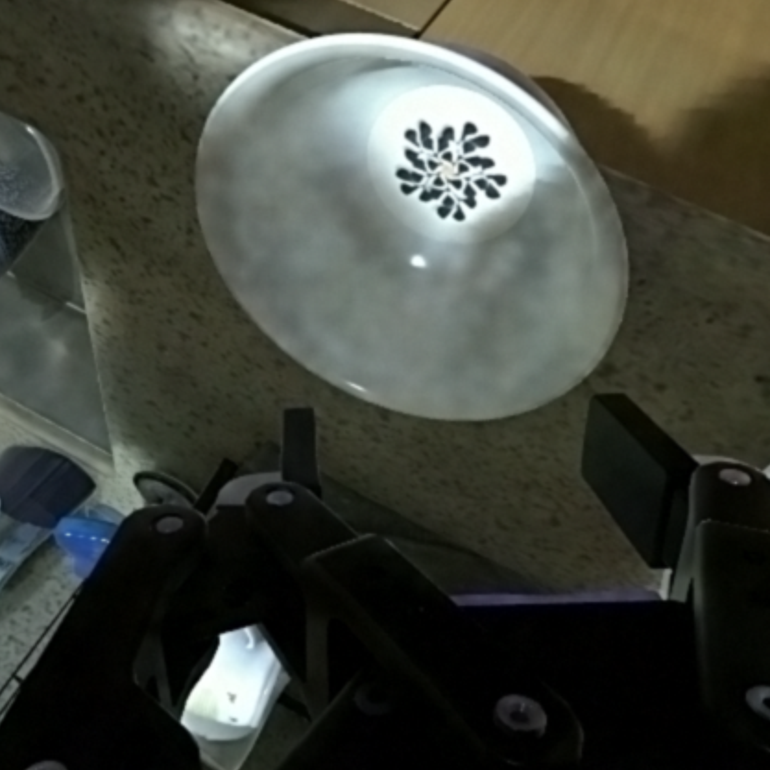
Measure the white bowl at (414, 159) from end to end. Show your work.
Physical span ~ 14.4 cm
Edges: (195, 200), (627, 252)
Apparent span = sqrt((627 - 195)**2 + (252 - 200)**2) = 435 px
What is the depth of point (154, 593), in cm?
10.0
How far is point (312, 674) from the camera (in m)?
0.11
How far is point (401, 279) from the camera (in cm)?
30.2
